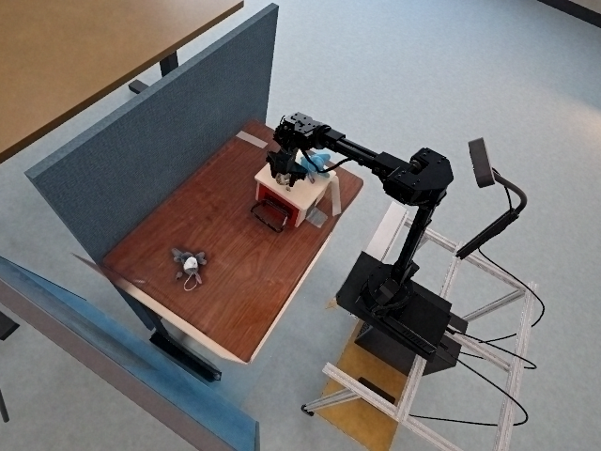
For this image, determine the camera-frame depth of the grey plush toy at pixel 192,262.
763 millimeters

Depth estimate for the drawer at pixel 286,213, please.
868 millimeters

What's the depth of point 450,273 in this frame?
911 millimeters

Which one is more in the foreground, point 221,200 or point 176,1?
point 221,200

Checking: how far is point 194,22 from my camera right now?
1269 millimeters

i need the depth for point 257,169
982 millimeters

